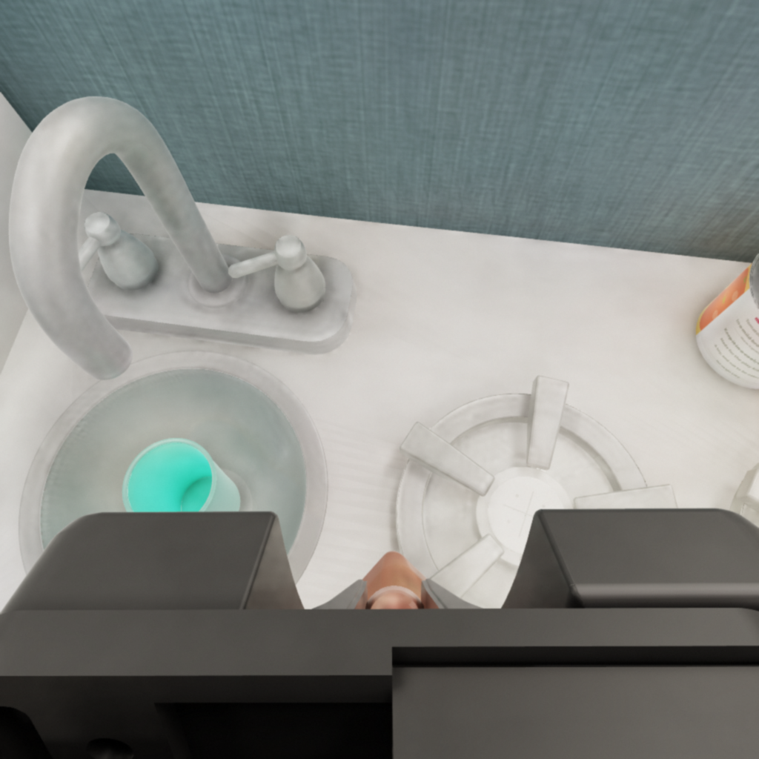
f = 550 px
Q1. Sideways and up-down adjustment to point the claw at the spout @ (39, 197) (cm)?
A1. 10.5 to the left; 9.5 up

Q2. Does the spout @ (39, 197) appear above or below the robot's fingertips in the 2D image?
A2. above

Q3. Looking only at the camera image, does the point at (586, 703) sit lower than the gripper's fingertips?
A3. yes

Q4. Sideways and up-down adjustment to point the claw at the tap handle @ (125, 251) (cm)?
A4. 14.0 to the left; 4.3 up

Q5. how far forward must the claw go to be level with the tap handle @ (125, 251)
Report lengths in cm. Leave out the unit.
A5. 18.4

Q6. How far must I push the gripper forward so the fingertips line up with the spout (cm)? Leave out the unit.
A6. 6.3

